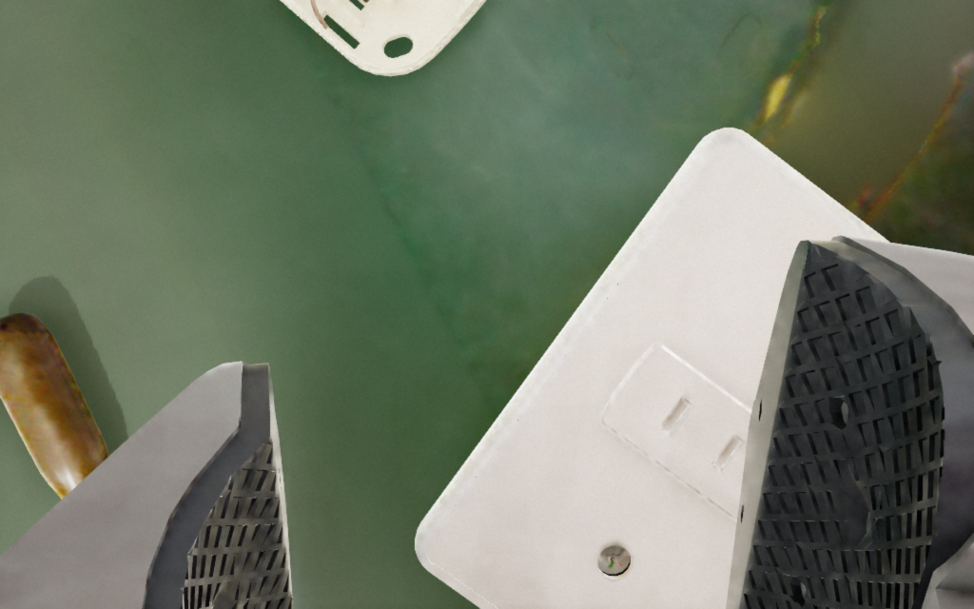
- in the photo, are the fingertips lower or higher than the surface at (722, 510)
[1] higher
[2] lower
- 1
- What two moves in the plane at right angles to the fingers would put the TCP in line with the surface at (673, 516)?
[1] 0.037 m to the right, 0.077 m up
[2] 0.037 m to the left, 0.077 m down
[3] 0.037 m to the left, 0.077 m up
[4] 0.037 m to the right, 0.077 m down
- 4
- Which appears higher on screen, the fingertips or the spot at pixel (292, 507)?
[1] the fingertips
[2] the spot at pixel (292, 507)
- 1
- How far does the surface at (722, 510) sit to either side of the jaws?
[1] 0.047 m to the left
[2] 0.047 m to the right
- 2
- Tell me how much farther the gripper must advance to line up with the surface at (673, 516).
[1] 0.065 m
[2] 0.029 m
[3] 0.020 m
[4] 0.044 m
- 1
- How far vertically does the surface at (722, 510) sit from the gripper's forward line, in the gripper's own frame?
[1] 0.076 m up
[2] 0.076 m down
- 2
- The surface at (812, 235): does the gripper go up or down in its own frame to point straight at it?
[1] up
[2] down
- 2
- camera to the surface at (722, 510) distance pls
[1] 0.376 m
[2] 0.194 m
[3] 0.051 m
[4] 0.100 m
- 2
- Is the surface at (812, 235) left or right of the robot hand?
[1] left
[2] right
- 2
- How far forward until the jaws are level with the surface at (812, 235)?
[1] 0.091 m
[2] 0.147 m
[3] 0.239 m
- 1
